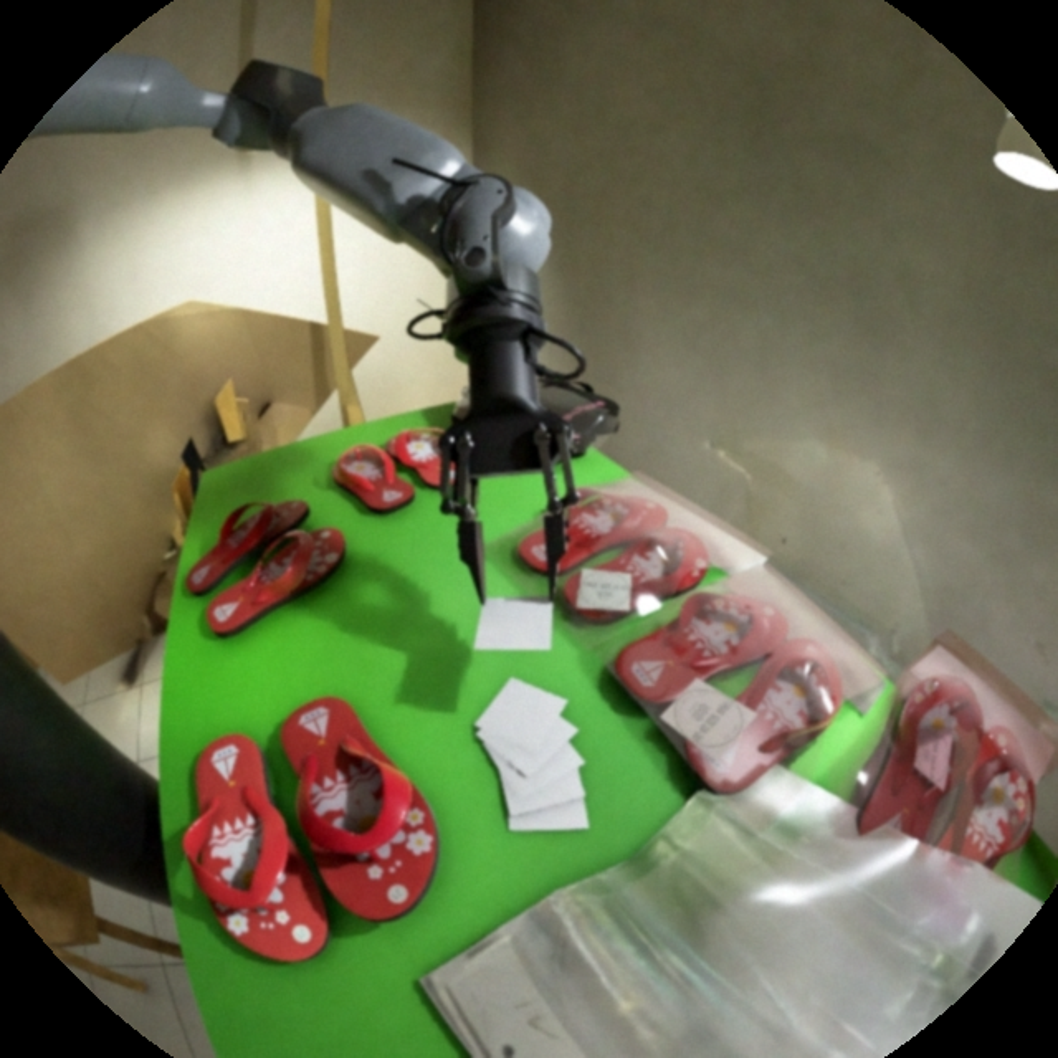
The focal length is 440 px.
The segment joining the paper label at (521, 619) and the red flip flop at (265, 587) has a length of 9.7 inches.
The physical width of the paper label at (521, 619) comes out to 1.9 inches.
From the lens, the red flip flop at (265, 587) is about 13.8 inches away.
